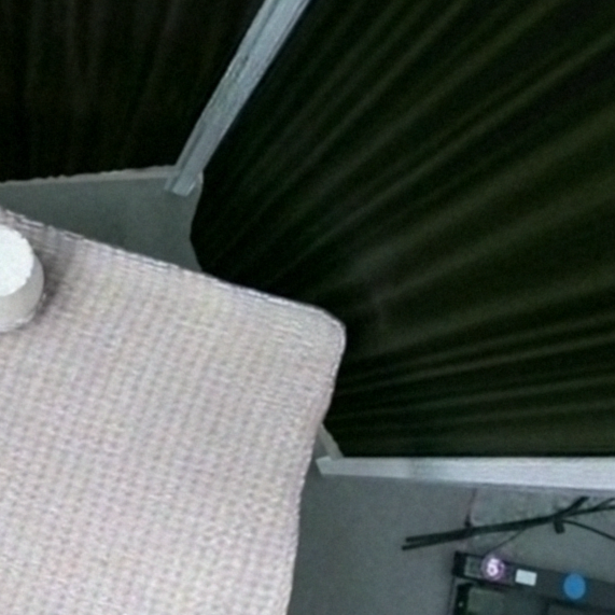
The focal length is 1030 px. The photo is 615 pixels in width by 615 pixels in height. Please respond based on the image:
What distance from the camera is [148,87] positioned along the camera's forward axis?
113.2cm

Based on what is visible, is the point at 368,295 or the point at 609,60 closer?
the point at 609,60

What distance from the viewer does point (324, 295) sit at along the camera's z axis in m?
1.042

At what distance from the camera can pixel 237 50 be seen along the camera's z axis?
106.2 cm

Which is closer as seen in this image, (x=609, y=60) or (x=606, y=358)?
(x=609, y=60)

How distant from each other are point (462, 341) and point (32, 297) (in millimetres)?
337

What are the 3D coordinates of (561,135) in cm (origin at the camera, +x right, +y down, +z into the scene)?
(14.0, -9.5, 55.9)

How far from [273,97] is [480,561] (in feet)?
2.963

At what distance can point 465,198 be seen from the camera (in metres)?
0.688

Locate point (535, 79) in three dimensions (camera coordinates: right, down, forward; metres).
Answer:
(0.126, -0.126, 0.558)

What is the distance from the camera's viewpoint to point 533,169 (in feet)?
1.973

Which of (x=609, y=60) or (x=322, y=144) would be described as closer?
(x=609, y=60)

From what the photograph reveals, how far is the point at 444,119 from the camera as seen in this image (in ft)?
2.190

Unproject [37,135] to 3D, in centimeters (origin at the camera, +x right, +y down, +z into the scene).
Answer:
(-33.0, -21.1, 124.4)

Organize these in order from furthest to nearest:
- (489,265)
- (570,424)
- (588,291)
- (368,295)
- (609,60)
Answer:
(368,295)
(570,424)
(489,265)
(588,291)
(609,60)

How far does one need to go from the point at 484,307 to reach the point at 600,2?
29.1 centimetres

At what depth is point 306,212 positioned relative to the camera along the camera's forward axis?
0.982 metres

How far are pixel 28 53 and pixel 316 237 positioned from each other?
0.330 metres

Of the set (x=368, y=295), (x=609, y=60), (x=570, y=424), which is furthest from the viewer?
(x=368, y=295)

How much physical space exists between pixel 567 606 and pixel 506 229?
118.0 cm

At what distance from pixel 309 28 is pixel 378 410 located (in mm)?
493

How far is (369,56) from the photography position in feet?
2.380

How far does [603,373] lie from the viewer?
73.3cm
